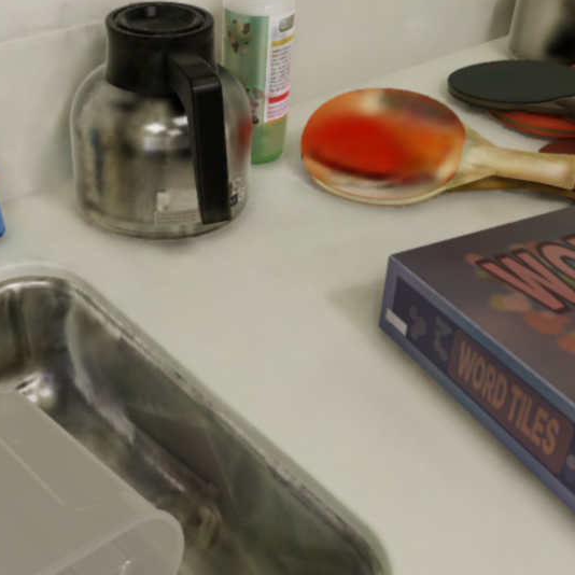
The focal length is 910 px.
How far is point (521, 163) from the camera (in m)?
0.843
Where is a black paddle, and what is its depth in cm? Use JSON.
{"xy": [529, 88], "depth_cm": 101.5}
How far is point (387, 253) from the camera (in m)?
0.788
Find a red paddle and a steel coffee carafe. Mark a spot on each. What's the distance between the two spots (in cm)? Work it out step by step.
Red paddle: pixel (372, 151), depth ≈ 88.2 cm
Steel coffee carafe: pixel (166, 179), depth ≈ 76.2 cm
Difference across the image ≈ 19.9 cm
Depth difference = 88.2 − 76.2 = 12.0 cm
Distance = √(difference across the image² + depth difference²) = √(19.9² + 12.0²) = 23.2 cm
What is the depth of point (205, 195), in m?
0.718
